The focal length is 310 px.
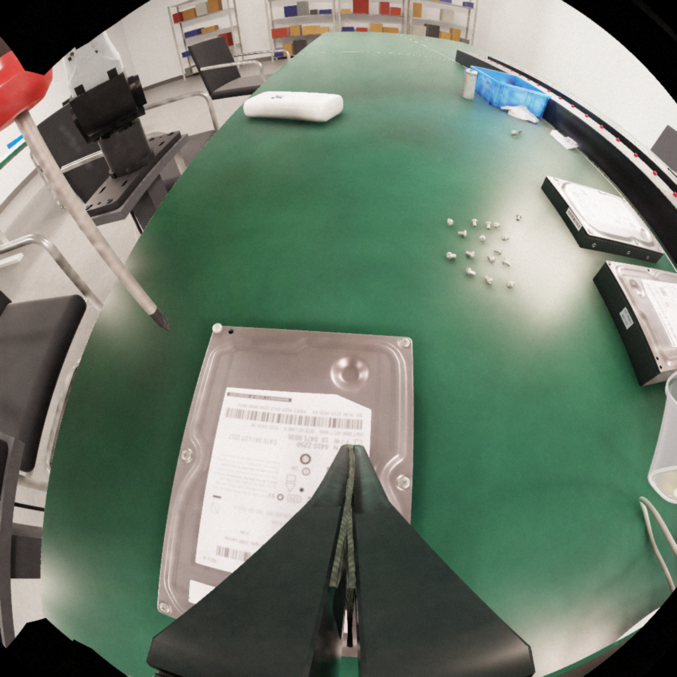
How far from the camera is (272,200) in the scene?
255mm

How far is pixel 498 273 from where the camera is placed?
204 mm

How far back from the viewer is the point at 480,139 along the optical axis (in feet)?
1.108

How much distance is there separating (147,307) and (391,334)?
129mm

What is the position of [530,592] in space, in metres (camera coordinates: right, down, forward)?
(0.097, 0.128, 0.099)

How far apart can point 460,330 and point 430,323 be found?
0.019 meters

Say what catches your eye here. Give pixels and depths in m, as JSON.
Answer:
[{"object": "hard drive", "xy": [601, 221], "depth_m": 0.217}, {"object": "white case", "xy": [270, 102], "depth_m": 0.353}]

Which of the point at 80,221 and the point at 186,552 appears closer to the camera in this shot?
the point at 80,221

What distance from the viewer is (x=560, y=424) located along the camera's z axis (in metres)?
0.145

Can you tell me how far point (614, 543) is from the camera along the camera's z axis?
0.335ft

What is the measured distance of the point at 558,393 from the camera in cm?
15.5

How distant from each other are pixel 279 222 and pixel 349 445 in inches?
7.79

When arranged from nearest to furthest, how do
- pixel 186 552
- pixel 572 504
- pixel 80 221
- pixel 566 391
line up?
pixel 80 221, pixel 186 552, pixel 572 504, pixel 566 391

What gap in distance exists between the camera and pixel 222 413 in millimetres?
130

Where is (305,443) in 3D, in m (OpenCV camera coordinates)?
(-0.014, 0.043, 0.123)

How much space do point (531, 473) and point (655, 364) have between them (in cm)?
12.7

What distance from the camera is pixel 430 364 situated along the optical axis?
0.554ft

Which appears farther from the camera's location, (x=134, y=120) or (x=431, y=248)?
(x=134, y=120)
